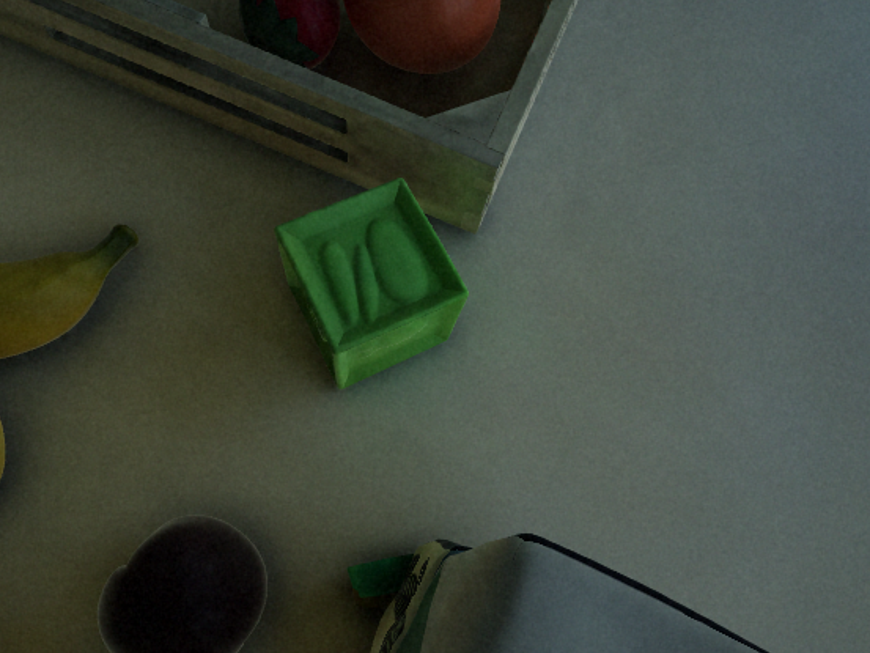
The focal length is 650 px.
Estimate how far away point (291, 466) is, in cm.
26.6
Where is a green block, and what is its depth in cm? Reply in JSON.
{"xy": [392, 271], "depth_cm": 23.7}
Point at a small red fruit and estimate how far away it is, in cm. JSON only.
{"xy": [299, 22], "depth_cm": 28.2}
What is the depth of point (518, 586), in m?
0.11
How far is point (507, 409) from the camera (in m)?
0.28
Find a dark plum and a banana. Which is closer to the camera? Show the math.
Dark plum: pixel (208, 575), depth ≈ 20.5 cm
Banana: pixel (40, 310), depth ≈ 24.5 cm
Depths: 20.5 < 24.5
Answer: dark plum
